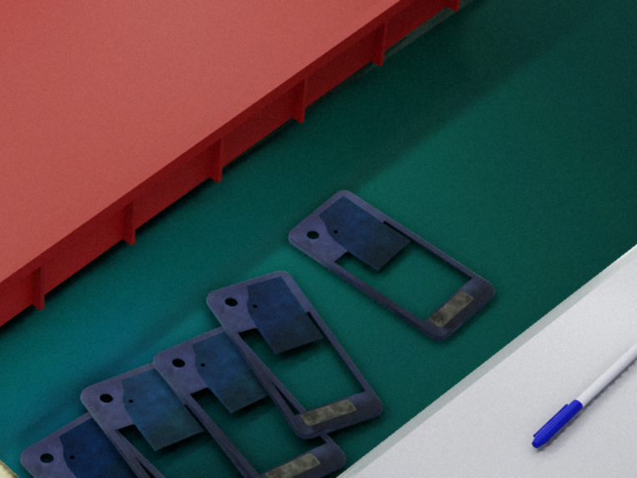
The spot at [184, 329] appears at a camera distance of 7.5 ft.
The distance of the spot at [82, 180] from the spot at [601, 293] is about 1.4 ft.
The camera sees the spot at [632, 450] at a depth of 7.3 ft.
